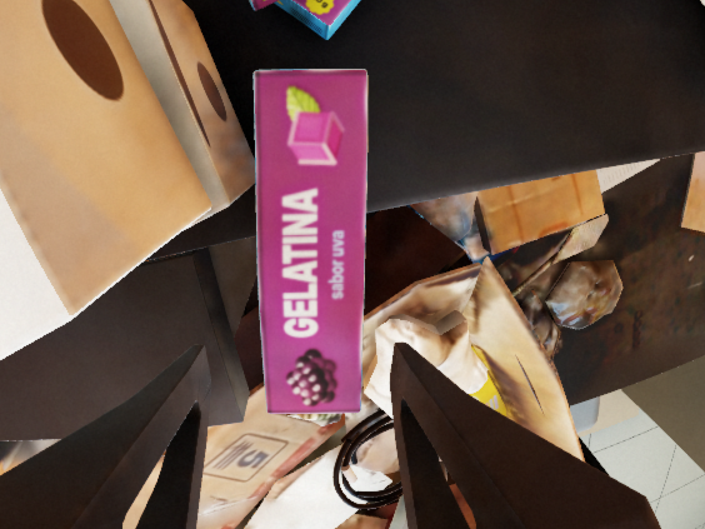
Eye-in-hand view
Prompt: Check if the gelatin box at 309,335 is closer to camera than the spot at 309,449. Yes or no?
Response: yes

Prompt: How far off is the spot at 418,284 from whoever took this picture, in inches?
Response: 11.2 in

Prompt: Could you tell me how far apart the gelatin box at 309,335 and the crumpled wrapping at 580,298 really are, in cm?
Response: 57.7 cm

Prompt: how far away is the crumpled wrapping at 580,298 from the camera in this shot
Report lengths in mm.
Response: 588 mm

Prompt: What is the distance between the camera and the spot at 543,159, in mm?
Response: 197 mm

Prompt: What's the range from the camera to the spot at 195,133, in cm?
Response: 10.7 cm

